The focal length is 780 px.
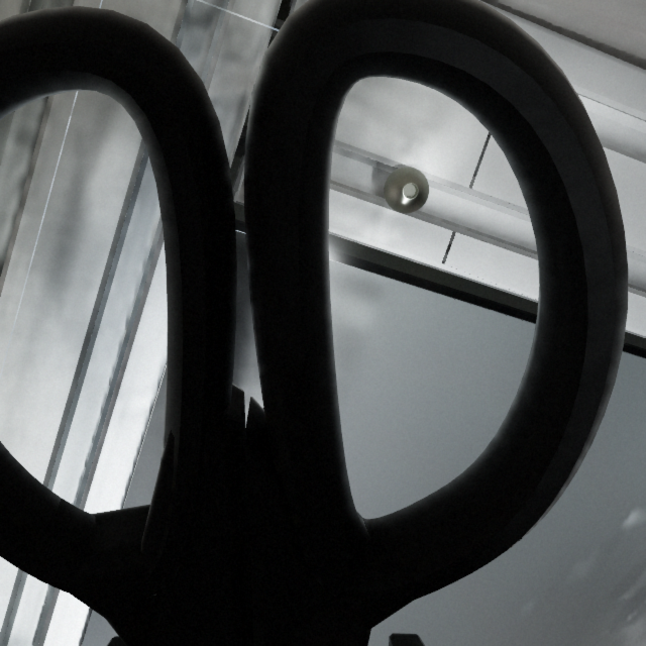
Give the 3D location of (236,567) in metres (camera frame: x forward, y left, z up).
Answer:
(0.079, 0.009, -0.025)

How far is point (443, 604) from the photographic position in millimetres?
203

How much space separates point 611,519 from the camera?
8.15 inches

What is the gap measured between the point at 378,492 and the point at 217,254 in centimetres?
13.8

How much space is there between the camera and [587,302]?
6.5 cm

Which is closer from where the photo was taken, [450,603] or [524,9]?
[524,9]

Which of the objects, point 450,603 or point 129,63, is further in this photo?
point 450,603

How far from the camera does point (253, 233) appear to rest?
2.52 inches

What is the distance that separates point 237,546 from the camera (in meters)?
0.078

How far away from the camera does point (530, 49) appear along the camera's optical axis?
5.8 cm

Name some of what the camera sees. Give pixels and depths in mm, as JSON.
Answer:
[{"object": "black scissors", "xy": [229, 571], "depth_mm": 79}]

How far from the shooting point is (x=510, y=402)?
19.4 centimetres

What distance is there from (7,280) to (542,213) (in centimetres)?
13.7

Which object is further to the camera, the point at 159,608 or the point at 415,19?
the point at 159,608

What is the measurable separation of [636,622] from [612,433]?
0.058 m

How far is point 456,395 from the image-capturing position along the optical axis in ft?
0.627

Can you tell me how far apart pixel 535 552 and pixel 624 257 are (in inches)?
6.20

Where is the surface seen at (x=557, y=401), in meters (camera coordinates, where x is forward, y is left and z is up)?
(0.071, -0.021, -0.007)
